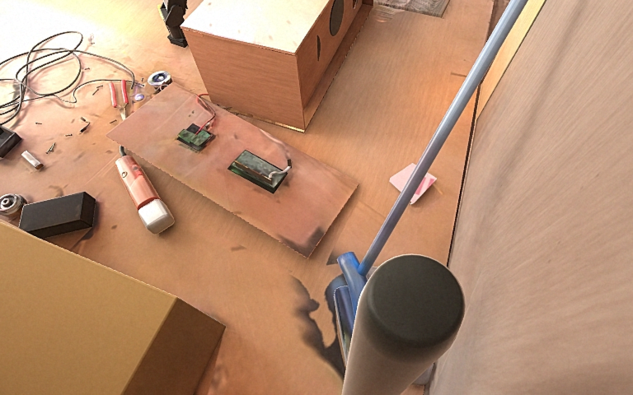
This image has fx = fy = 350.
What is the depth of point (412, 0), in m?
1.293
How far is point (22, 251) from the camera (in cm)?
54.8
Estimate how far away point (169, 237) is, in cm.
85.9
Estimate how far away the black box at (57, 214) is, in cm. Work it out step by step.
Real span ~ 9.2 cm
Opposite edges: (53, 198), (62, 234)
Span in pixels = sqrt((62 - 53)**2 + (234 - 198)**2) = 37 px
Distance = focal length * real span / span in pixels = 350 * 9.2 / 37 = 87.0 cm
